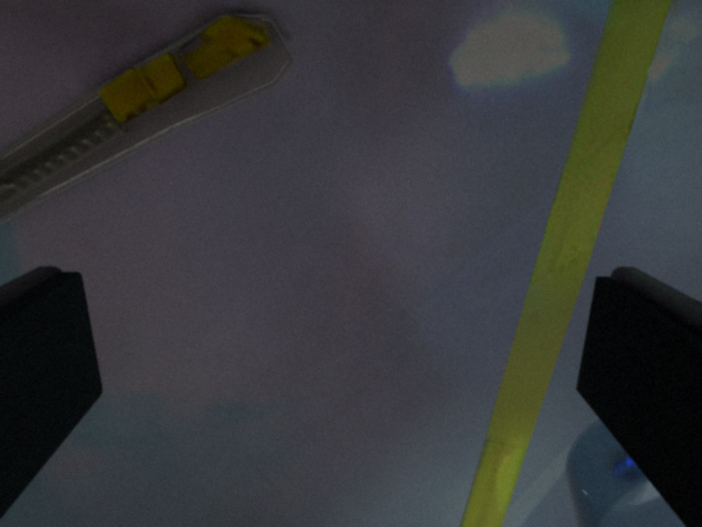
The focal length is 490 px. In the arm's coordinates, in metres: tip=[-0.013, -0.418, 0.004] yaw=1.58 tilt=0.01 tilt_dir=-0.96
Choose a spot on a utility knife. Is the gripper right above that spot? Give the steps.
Utility knife: pixel (139, 99)
Where the gripper would land: (344, 207)
Offset right in the picture ~ -0.061 m
Offset up in the picture ~ 0.035 m
Picture right, in the arm's axes = (cos(yaw), sin(yaw)) = (cos(1.58), sin(1.58)) = (-0.009, 1.000)
Picture up, in the arm's axes = (-sin(yaw), cos(yaw)) = (-1.000, -0.009)
Move = offset right * picture right + offset up * picture up = -0.061 * (-0.009, 1.000) + 0.035 * (-1.000, -0.009) = (-0.034, -0.061) m
Target = tip + move = (-0.013, -0.418) + (-0.034, -0.061) = (-0.047, -0.479) m
Distance to move = sqrt((-0.034)**2 + (-0.061)**2) = 0.070 m
Lined up (within 0.02 m)? 0.070 >= 0.02, so no
